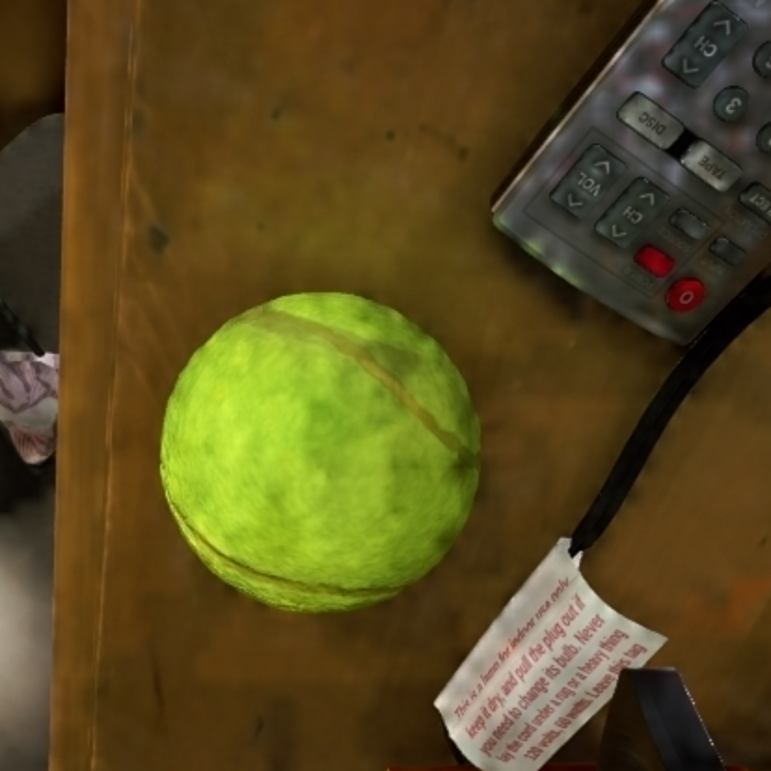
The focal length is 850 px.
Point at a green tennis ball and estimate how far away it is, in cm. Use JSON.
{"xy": [284, 490], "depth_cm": 13.7}
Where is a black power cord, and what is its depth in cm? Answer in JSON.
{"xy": [490, 727], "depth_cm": 22.1}
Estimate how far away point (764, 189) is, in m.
0.15
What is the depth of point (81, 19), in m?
0.16
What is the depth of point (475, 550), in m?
0.22
